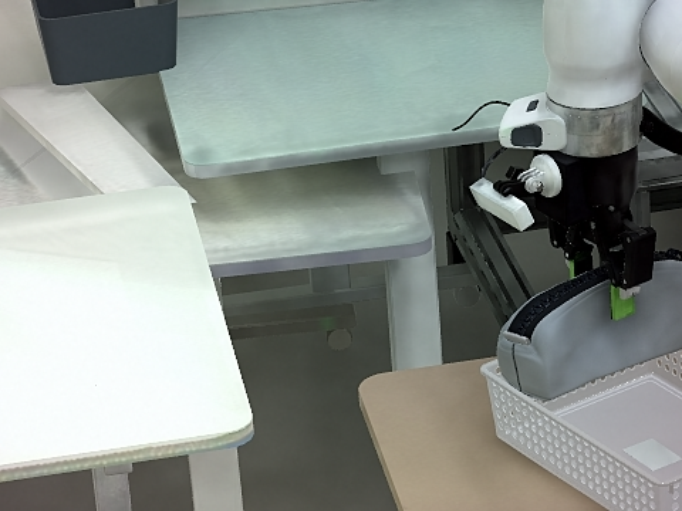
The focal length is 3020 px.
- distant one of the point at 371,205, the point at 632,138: the point at 371,205
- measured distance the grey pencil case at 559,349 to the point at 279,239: 1.04 metres
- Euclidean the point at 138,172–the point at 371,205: 0.30 metres
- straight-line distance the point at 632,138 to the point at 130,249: 0.78 metres
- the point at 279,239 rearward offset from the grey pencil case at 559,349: 1.00 metres
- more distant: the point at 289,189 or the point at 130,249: the point at 289,189
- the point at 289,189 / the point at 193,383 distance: 0.91 metres
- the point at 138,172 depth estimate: 3.84 metres
